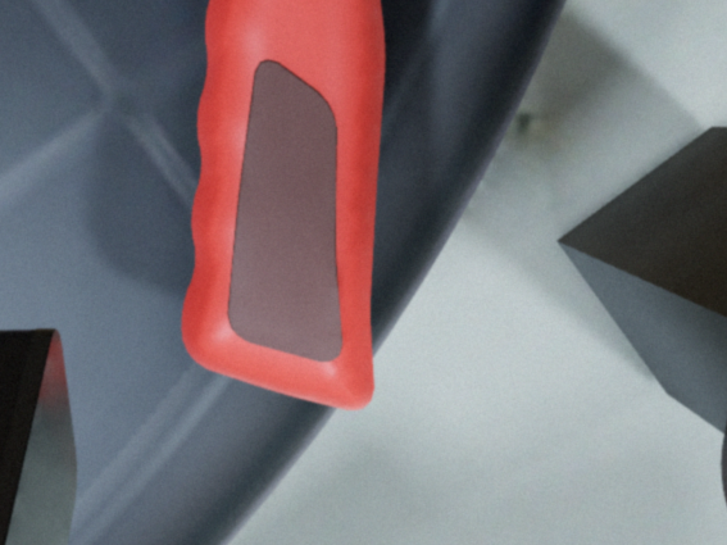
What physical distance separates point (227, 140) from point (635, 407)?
31.89 inches

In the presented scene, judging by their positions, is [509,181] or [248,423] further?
[509,181]

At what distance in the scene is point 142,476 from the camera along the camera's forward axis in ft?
1.176

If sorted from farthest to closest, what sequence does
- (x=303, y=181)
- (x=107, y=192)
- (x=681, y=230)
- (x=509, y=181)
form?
(x=509, y=181), (x=681, y=230), (x=107, y=192), (x=303, y=181)

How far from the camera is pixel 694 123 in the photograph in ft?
3.480

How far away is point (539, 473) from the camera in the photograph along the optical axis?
1079 mm

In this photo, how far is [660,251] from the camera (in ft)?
2.764

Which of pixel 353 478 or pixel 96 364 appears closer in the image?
pixel 96 364

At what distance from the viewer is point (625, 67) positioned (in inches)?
41.46

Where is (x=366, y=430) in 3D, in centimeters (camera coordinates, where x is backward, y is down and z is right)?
(-106.7, 10.8, 0.2)

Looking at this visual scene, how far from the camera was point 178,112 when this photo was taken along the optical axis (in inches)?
13.75

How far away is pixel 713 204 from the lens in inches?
33.81

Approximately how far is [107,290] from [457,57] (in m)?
0.096

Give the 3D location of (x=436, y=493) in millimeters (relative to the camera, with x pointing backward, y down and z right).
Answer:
(-1076, 151, 50)

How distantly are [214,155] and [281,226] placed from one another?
0.020 meters

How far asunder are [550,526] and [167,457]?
2.486 ft

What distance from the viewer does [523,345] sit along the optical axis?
42.08 inches
